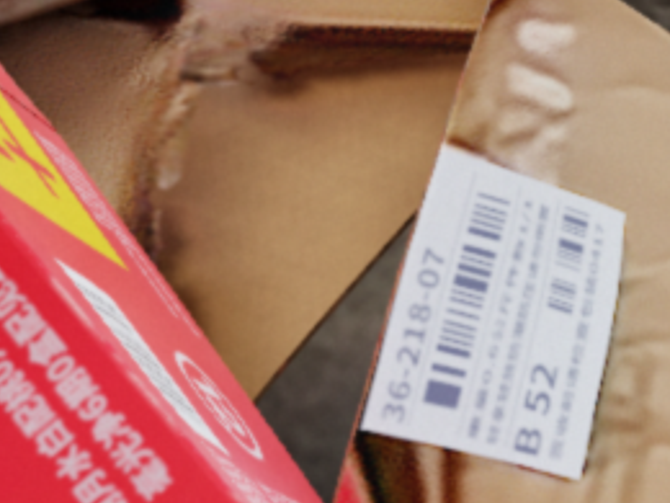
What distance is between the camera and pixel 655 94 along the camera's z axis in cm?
65.7

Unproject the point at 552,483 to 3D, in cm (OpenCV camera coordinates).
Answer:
(5.8, 6.2, 59.0)

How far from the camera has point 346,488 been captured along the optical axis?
56.7 cm

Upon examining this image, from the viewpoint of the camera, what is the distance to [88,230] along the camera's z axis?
557 millimetres

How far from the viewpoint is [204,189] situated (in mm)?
671

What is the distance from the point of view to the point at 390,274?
0.845 metres

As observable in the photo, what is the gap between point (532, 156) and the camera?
61.8 centimetres

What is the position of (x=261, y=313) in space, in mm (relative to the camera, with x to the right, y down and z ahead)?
(-21, 18, 639)

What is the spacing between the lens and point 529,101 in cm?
62.3

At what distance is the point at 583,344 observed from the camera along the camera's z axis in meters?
0.608

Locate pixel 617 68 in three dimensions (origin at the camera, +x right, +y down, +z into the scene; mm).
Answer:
(81, -53, 649)

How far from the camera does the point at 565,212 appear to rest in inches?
24.37
